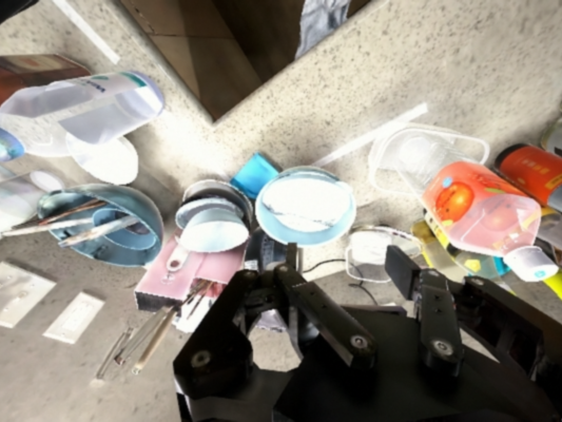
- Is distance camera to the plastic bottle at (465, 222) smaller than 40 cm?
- yep
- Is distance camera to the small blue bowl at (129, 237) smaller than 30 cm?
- nope
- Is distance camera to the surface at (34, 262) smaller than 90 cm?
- yep
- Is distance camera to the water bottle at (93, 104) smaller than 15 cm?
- nope
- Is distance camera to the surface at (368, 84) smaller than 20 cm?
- nope
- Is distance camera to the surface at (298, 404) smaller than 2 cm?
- nope
